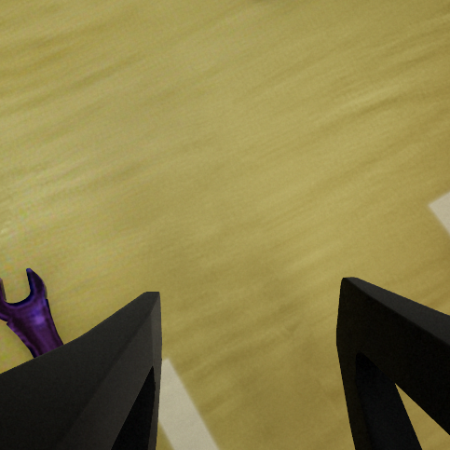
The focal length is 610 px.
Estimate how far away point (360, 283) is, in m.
0.103
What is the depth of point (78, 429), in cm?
5.4
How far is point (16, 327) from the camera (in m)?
0.189
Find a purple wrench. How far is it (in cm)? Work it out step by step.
Pixel: (35, 320)
Edge pixels: (3, 321), (49, 307)
Size in the image = sqrt((49 - 3)**2 + (321 - 307)**2) = 48 px
Physical size ~ 1.4 cm
Depth = focal length * physical size / size in the image = 610 * 1.4 / 48 = 17.8 cm
